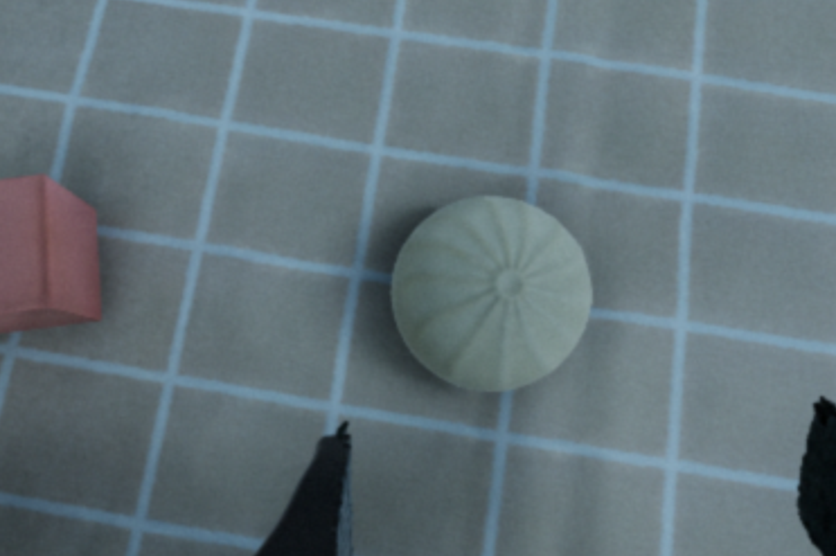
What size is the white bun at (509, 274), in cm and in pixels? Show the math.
Physical span ≈ 4.9 cm
Edges: (421, 363), (560, 224)
Span in pixels = √((560 - 421)² + (363 - 224)²) = 197 px
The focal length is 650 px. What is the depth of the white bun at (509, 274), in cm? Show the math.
Depth = focal length · physical span / span in pixels = 650 · 4.9 / 197 = 16.2 cm
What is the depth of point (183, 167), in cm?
19.7
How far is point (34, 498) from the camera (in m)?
0.179
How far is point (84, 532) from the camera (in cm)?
17.7
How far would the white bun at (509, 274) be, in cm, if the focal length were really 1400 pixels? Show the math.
Depth = focal length · physical span / span in pixels = 1400 · 4.9 / 197 = 34.8 cm
